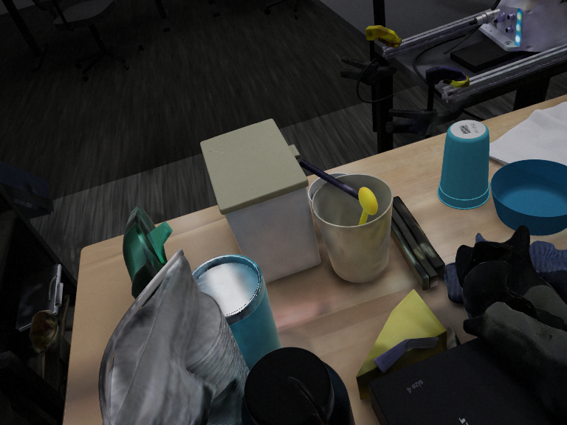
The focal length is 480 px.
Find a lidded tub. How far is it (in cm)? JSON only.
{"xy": [253, 158], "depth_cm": 63.2}
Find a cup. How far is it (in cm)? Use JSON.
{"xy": [352, 251], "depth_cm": 59.3}
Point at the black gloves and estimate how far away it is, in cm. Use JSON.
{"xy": [521, 327], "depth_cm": 43.7}
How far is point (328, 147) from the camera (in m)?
2.654
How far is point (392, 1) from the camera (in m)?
1.462
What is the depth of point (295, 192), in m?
0.586
